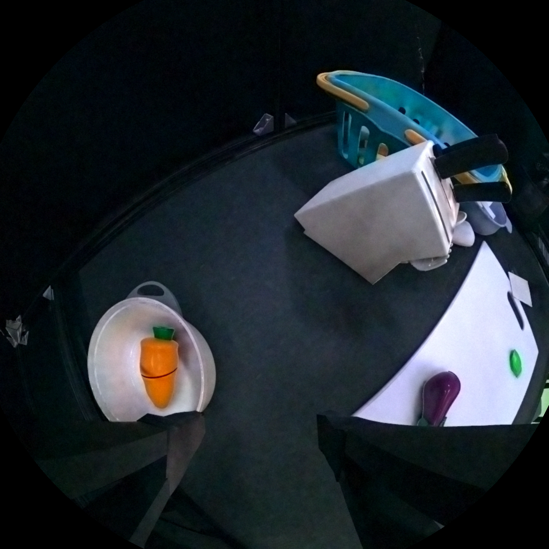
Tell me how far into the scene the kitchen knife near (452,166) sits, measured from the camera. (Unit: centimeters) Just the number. 8.7
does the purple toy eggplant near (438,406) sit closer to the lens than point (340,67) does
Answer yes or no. Yes
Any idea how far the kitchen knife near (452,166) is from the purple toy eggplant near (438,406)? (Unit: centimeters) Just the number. 20.0
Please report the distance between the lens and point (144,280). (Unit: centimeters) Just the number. 21.1
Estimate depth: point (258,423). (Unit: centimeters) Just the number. 15.8
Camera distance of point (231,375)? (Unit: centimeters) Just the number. 17.5
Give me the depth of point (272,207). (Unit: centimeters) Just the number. 24.4
